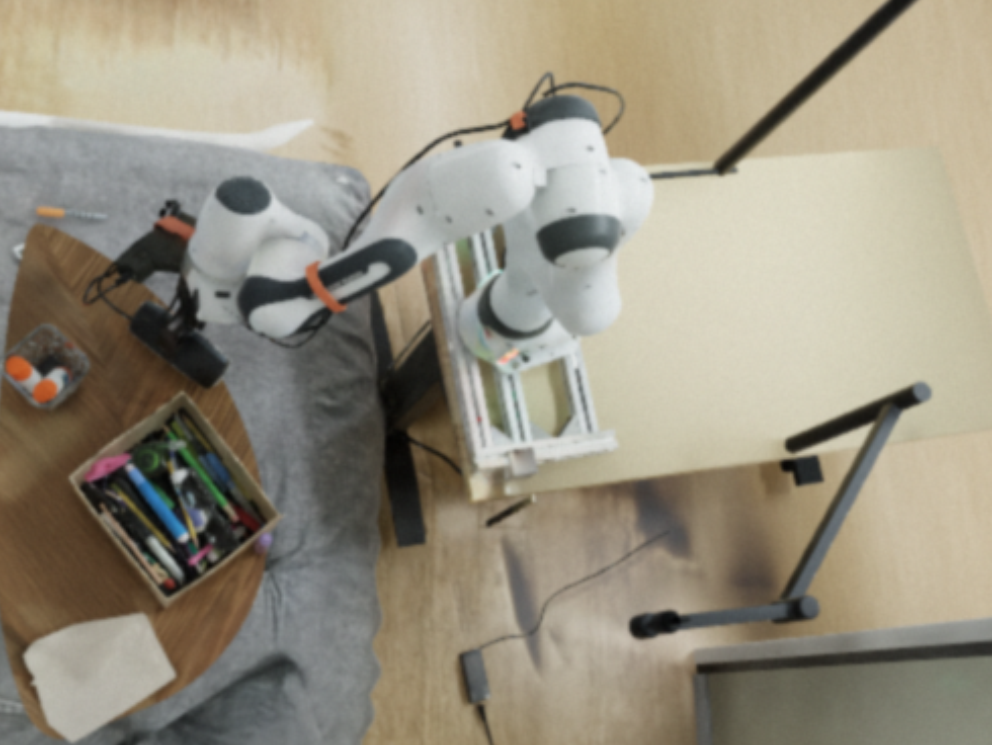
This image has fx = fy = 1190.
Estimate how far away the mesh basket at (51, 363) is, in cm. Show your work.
True size ≈ 10.6 cm
Edge pixels: (20, 392), (70, 342)
Size in the image = √((70 − 20)² + (392 − 342)²) = 71 px
Distance from the camera = focal length × true size ÷ size in the image = 1190 × 10.6 ÷ 71 = 177.7 cm
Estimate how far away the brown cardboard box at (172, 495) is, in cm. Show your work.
True size ≈ 24.9 cm
Edge pixels: (125, 433), (226, 564)
Size in the image = √((226 − 125)² + (564 − 433)²) = 165 px
Distance from the camera = focal length × true size ÷ size in the image = 1190 × 24.9 ÷ 165 = 179.6 cm
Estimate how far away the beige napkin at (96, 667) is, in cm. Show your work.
True size ≈ 14.3 cm
Edge pixels: (75, 624), (119, 714)
Size in the image = √((119 − 75)² + (714 − 624)²) = 100 px
Distance from the camera = focal length × true size ÷ size in the image = 1190 × 14.3 ÷ 100 = 170.2 cm
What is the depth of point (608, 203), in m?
1.461
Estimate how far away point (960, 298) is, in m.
2.494
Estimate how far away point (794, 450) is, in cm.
227.0
